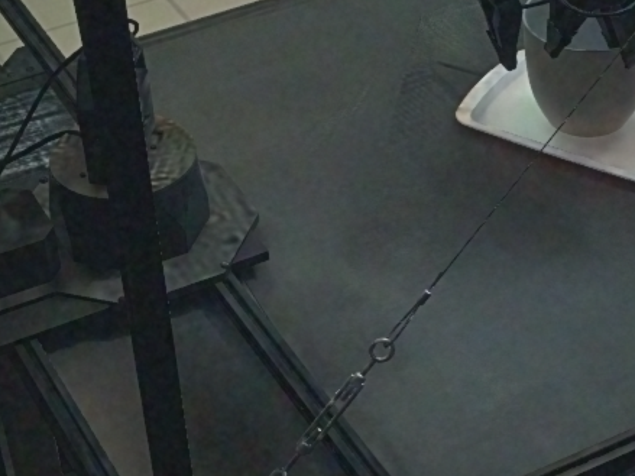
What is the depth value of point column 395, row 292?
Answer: Approximately 5 feet
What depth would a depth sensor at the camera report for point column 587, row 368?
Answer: Approximately 5 feet
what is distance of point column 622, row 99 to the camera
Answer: Approximately 5 feet
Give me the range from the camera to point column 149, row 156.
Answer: Approximately 5 feet
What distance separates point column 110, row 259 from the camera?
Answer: Approximately 5 feet
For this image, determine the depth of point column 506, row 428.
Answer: Approximately 4 feet
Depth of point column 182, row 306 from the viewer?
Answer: Approximately 5 feet
